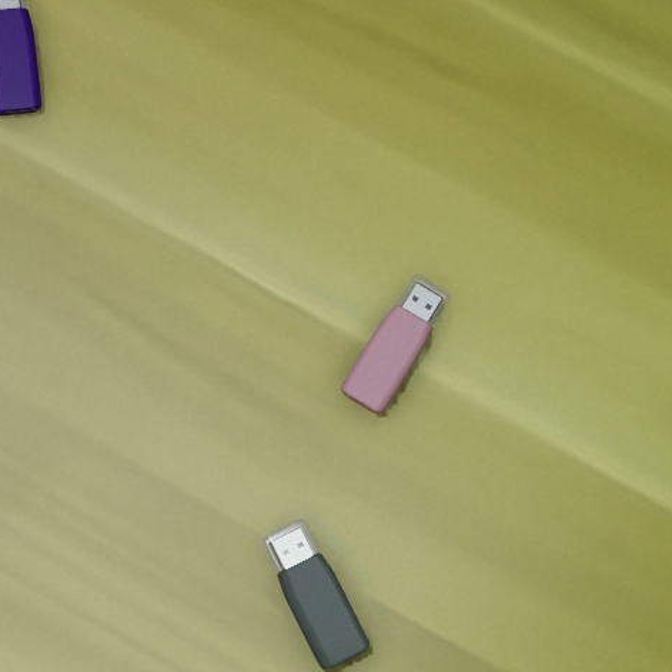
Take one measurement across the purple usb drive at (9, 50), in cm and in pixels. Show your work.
True span: about 4.1 cm
Edge pixels: (5, 8), (16, 113)
Span in pixels = sqrt((16 - 5)^2 + (113 - 8)^2) = 106 px
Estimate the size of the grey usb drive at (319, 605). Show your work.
True span: about 4.0 cm
Edge pixels: (298, 562), (347, 660)
Span in pixels = sqrt((347 - 298)^2 + (660 - 562)^2) = 110 px
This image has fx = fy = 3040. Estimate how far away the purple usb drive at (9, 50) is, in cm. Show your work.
Depth = focal length * true span / span in pixels = 3040 * 4.1 / 106 = 117.6 cm
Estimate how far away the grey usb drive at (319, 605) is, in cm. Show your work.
Depth = focal length * true span / span in pixels = 3040 * 4.0 / 110 = 110.5 cm
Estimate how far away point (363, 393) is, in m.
1.133
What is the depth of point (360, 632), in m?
1.118
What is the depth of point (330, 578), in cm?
112.2
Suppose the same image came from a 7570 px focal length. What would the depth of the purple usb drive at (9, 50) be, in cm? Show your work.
Depth = focal length * true span / span in pixels = 7570 * 4.1 / 106 = 292.8 cm
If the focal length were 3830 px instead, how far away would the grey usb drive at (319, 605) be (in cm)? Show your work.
Depth = focal length * true span / span in pixels = 3830 * 4.0 / 110 = 139.3 cm
